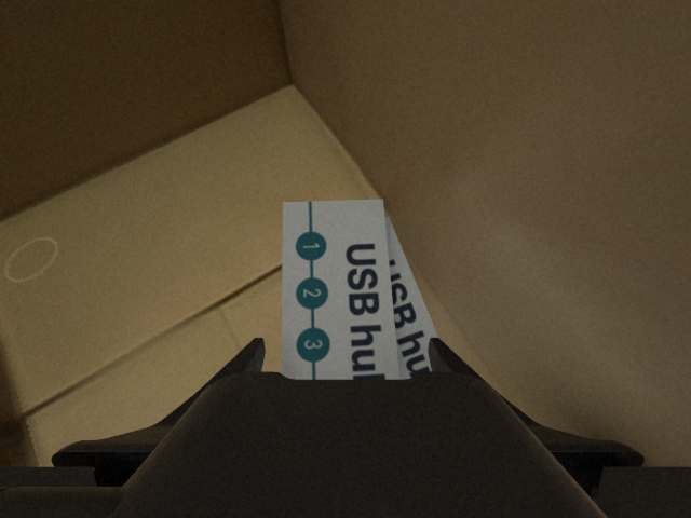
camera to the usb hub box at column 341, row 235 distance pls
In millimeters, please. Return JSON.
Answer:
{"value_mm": 187}
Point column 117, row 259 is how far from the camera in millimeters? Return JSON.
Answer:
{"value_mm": 233}
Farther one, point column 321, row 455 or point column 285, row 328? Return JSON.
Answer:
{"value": "point column 285, row 328"}
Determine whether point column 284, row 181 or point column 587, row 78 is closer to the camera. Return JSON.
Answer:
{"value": "point column 587, row 78"}
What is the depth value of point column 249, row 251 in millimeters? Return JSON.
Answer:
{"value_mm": 239}
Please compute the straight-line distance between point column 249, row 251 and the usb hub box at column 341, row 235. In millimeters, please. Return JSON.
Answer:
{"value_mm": 93}
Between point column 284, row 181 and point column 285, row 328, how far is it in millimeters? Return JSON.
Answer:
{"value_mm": 141}
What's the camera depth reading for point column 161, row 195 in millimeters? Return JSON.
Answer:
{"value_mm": 248}
